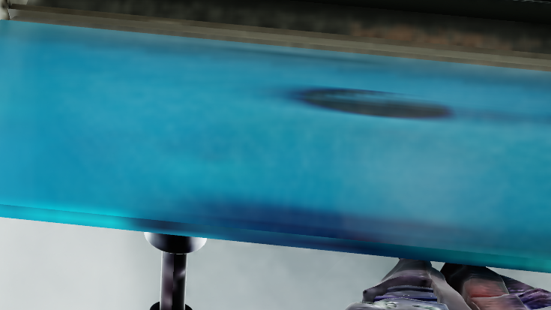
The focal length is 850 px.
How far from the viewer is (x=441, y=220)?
18.1 cm

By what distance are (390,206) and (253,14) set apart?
0.163 metres

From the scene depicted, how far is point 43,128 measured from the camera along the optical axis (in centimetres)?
21.0

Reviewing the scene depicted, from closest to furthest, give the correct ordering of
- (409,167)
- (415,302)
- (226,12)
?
1. (415,302)
2. (409,167)
3. (226,12)

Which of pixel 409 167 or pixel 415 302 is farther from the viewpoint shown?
pixel 409 167

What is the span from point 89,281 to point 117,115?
3.76 inches

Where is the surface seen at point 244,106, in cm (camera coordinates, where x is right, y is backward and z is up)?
(-0.9, -23.6, 1.3)

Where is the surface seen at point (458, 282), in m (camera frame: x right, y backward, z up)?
(0.038, -0.178, -0.027)

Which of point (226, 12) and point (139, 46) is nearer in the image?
point (139, 46)

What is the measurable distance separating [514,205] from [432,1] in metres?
0.157

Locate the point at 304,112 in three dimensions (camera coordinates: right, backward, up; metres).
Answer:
(0.008, -0.237, 0.012)

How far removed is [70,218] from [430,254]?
0.072m

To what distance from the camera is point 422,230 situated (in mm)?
175

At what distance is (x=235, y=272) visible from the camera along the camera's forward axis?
0.302 m

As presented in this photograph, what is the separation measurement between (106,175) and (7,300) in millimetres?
125

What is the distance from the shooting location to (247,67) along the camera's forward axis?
0.271 metres

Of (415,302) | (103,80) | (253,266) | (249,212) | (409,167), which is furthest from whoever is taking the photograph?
(253,266)

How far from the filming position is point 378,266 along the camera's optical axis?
0.306 meters

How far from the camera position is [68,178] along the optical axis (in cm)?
18.5

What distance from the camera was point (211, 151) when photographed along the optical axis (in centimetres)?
20.5

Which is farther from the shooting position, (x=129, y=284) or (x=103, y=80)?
(x=129, y=284)

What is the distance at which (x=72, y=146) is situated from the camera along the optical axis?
0.201m

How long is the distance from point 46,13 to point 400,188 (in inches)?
6.87
